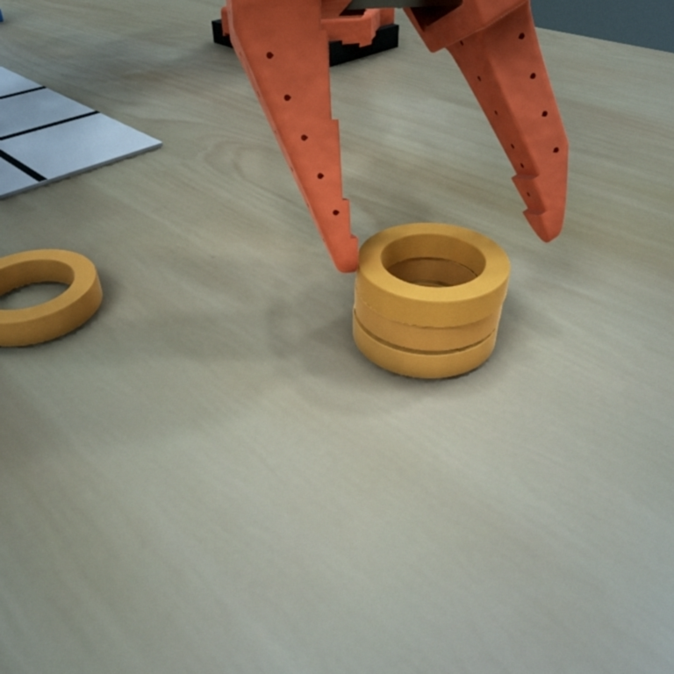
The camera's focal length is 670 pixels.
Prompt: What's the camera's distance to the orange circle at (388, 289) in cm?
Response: About 17.3 centimeters from the camera.

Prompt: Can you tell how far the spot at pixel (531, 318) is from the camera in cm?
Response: 20.8 centimeters from the camera.

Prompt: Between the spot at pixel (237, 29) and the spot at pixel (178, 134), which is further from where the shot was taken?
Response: I think the spot at pixel (178, 134).

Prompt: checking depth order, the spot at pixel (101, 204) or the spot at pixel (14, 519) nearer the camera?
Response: The spot at pixel (14, 519) is the nearer one.

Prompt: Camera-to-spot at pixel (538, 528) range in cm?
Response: Depth: 14.7 centimeters.

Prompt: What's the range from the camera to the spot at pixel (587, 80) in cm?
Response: 39.4 centimeters or so.

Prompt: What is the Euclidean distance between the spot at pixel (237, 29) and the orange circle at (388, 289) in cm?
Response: Estimated: 7.1 centimeters.

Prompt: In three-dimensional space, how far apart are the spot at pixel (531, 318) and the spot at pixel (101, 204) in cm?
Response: Roughly 17.4 centimeters.

